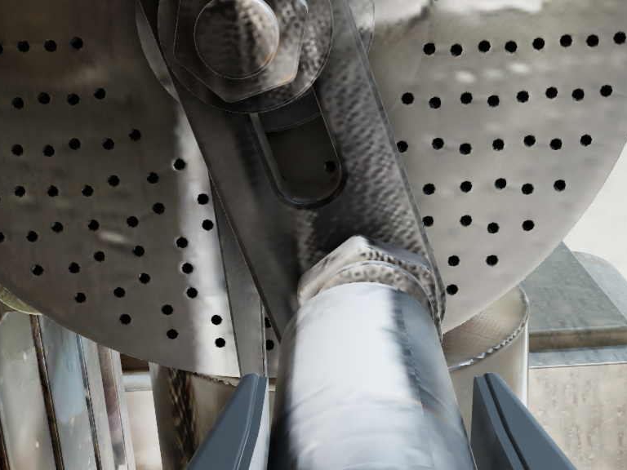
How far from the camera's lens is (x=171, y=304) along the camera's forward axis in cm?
18.4

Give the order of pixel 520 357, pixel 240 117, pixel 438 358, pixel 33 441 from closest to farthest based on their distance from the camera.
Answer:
1. pixel 438 358
2. pixel 240 117
3. pixel 520 357
4. pixel 33 441

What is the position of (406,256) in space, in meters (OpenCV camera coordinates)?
(0.015, 0.003, 0.144)

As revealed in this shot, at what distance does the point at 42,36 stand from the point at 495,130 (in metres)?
0.09

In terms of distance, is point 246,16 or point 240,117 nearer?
point 246,16

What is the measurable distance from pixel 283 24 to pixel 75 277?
3.16 inches

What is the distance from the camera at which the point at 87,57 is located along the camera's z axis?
0.554ft

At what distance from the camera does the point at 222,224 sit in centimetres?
17.2

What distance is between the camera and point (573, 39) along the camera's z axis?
0.17 meters

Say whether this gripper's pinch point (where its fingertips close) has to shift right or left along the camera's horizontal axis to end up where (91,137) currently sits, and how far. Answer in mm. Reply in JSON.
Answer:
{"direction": "left", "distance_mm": 50}

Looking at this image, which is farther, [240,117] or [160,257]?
[160,257]

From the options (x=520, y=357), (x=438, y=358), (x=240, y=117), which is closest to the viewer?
(x=438, y=358)

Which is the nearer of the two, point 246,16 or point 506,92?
point 246,16

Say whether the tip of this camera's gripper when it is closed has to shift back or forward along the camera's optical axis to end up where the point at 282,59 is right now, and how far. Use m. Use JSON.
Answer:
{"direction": "forward", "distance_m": 0.019}

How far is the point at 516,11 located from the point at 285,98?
0.173ft

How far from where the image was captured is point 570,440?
2.333ft

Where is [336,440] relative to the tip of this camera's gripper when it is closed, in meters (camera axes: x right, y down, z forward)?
(-0.006, -0.002, -0.019)

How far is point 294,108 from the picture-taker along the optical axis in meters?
0.17

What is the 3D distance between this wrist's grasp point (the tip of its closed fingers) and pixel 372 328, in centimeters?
1.2

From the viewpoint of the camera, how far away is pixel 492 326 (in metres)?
0.34

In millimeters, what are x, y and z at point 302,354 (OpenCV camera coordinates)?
(-1, 15, 114)

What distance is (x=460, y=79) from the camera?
0.556 feet

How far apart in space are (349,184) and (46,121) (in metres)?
0.06

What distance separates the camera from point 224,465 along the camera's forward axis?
8.6 centimetres

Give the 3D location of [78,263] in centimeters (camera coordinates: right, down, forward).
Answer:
(-4.6, 0.6, 18.1)

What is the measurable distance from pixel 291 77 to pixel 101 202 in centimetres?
6.4

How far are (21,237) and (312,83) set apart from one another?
74 mm
